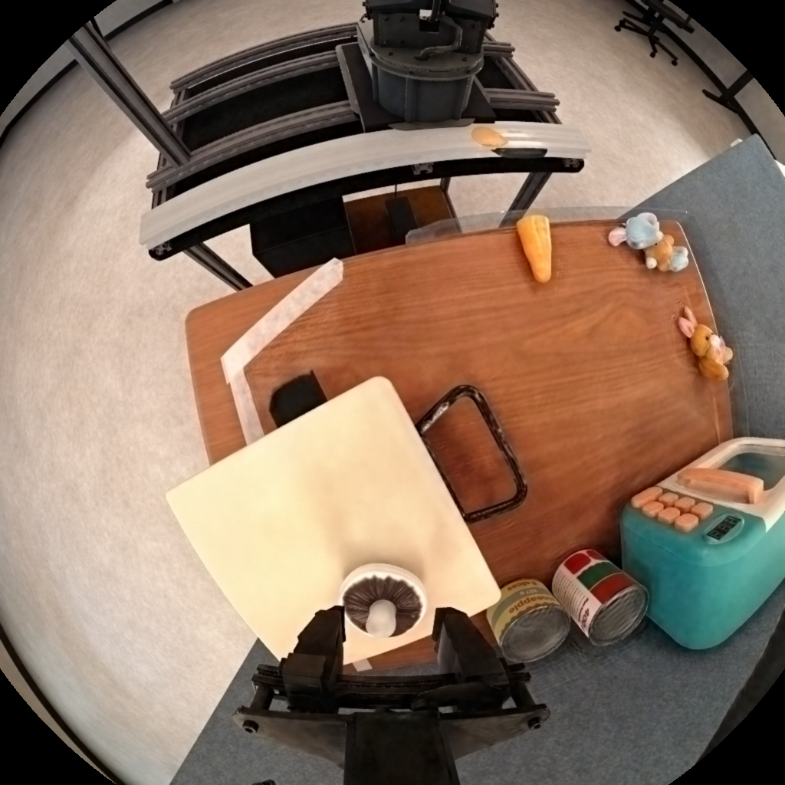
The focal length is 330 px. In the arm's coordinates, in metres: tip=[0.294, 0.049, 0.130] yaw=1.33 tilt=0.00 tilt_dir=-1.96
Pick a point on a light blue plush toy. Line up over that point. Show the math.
Light blue plush toy: at (655, 253)
Going straight down, the gripper lands at: (391, 588)
Error right in the image: about 0.281 m
Error up in the image: about 0.256 m
Image right, in the arm's axes = (cos(yaw), sin(yaw)) = (cos(1.33), sin(1.33)) = (0.238, 0.971)
Image up, in the arm's axes = (-sin(yaw), cos(yaw)) = (-0.971, 0.238)
Move = error right * image right + error up * image up = 0.281 * (0.238, 0.971) + 0.256 * (-0.971, 0.238) = (-0.182, 0.334) m
Goal = tip + move = (0.294, 0.049) + (-0.182, 0.334) = (0.112, 0.383) m
Length of the move = sqrt((-0.182)^2 + 0.334^2) = 0.380 m
Already lined up (within 0.02 m)? 0.380 >= 0.02, so no
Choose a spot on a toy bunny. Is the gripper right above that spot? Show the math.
Toy bunny: at (710, 348)
Going straight down, the gripper lands at: (391, 588)
Error right in the image: about 0.342 m
Error up in the image: about 0.155 m
Image right, in the arm's axes = (cos(yaw), sin(yaw)) = (cos(1.33), sin(1.33)) = (0.238, 0.971)
Image up, in the arm's axes = (-sin(yaw), cos(yaw)) = (-0.971, 0.238)
Move = error right * image right + error up * image up = 0.342 * (0.238, 0.971) + 0.155 * (-0.971, 0.238) = (-0.069, 0.369) m
Goal = tip + move = (0.294, 0.049) + (-0.069, 0.369) = (0.225, 0.418) m
Length of the move = sqrt((-0.069)^2 + 0.369^2) = 0.375 m
Lined up (within 0.02 m)? 0.375 >= 0.02, so no
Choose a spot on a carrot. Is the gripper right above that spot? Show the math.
Carrot: at (539, 261)
Going straight down, the gripper lands at: (391, 588)
Error right in the image: about 0.127 m
Error up in the image: about 0.221 m
Image right, in the arm's axes = (cos(yaw), sin(yaw)) = (cos(1.33), sin(1.33)) = (0.238, 0.971)
Image up, in the arm's axes = (-sin(yaw), cos(yaw)) = (-0.971, 0.238)
Move = error right * image right + error up * image up = 0.127 * (0.238, 0.971) + 0.221 * (-0.971, 0.238) = (-0.184, 0.176) m
Goal = tip + move = (0.294, 0.049) + (-0.184, 0.176) = (0.110, 0.225) m
Length of the move = sqrt((-0.184)^2 + 0.176^2) = 0.255 m
Lined up (within 0.02 m)? 0.255 >= 0.02, so no
